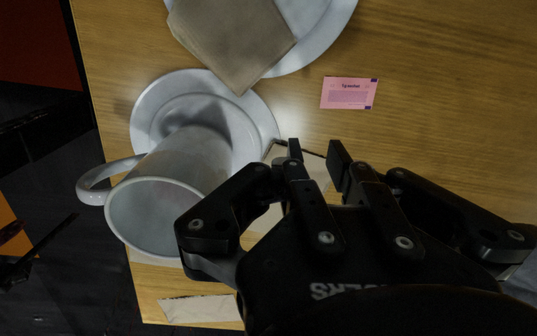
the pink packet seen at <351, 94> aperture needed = 0.034 meters
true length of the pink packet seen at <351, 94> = 0.060 meters
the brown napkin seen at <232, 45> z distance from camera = 0.221 meters
